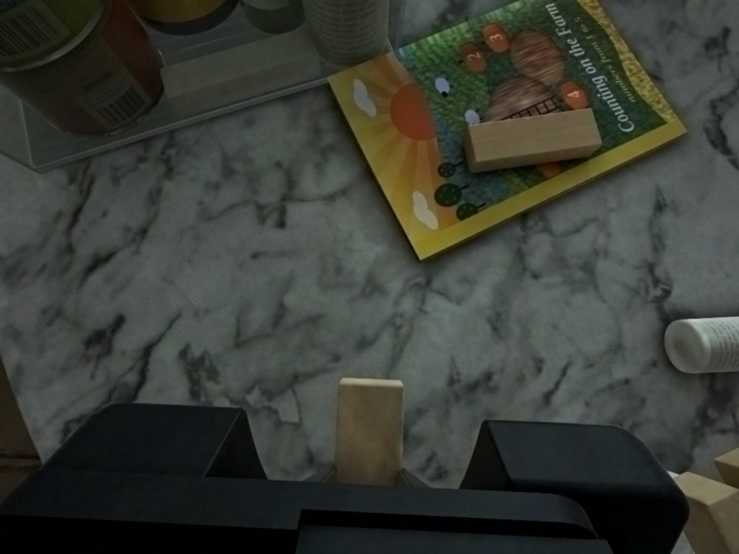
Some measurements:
The arm's lateral step to align the jaws with the white tube is 17.4cm to the right.
Aligning the claw with the wooden block seen at (527, 150) in the tool frame takes 8.7cm to the right and 10.7cm up.
To bring the jaws onto the white tube vertically in the wrist view, the gripper should travel 1.6cm up.
The forward offset of the white tube from the gripper's fingertips along the approach axis is 6.5cm.
The range from the camera to the wooden block seen at (527, 150) is 22.6cm.
